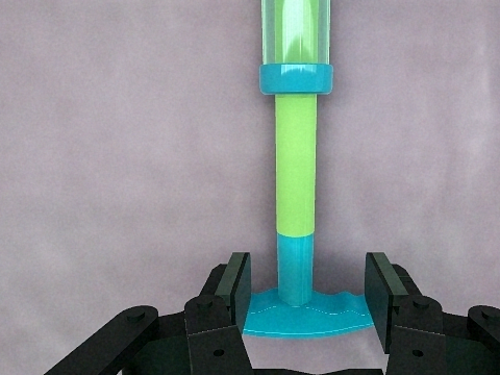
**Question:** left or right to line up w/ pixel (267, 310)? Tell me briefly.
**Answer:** Pretty sure it's left.

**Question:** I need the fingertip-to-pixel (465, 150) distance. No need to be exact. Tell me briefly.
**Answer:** roughly 4 inches

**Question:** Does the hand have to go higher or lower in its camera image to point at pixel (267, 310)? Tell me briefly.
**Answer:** In the picture, down.

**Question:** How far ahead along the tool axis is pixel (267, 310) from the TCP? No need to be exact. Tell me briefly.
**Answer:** 1 inch or so.

